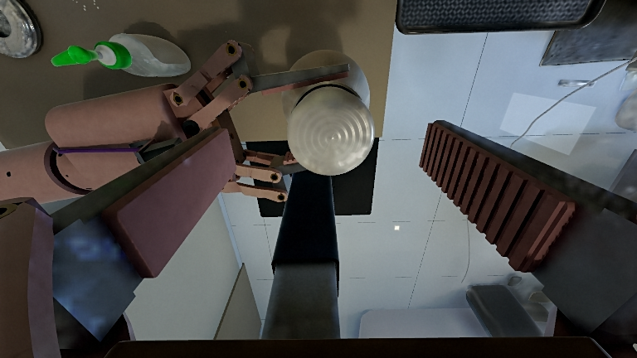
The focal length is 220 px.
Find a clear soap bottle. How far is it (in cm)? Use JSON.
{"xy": [158, 59], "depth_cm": 29.8}
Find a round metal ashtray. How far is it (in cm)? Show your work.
Pixel: (26, 45)
Edge pixels: (18, 2), (18, 57)
Span in the image = 57 − 2 = 55 px
Actual span ≈ 8.5 cm
Distance = focal length × actual span ÷ span in the image = 220 × 8.5 ÷ 55 = 34.0 cm
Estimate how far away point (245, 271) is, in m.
1.76
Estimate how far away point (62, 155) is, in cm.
15.5
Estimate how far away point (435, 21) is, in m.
0.40
